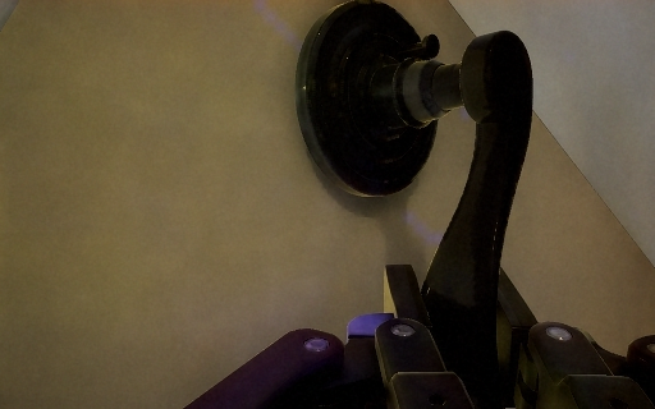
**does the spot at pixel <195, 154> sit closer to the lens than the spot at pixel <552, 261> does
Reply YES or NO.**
YES.

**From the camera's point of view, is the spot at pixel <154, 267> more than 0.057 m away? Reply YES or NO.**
YES.

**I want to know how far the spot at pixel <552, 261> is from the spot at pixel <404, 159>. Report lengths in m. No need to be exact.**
0.14 m.

